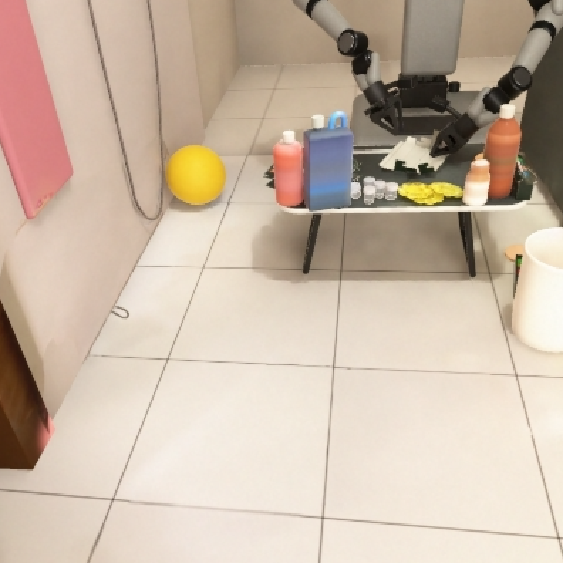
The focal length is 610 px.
Question: How wide is the large blue bottle at column 336, row 185?
1. 0.4 feet 2. 0.6 feet
Answer: 1

Question: How wide is the yellow ball at column 186, row 182?
1. 1.4 feet 2. 0.6 feet 3. 0.4 feet 4. 1.0 feet
Answer: 2

Question: The large blue bottle at column 336, row 185 length?
1. 0.7 feet 2. 1.0 feet
Answer: 1

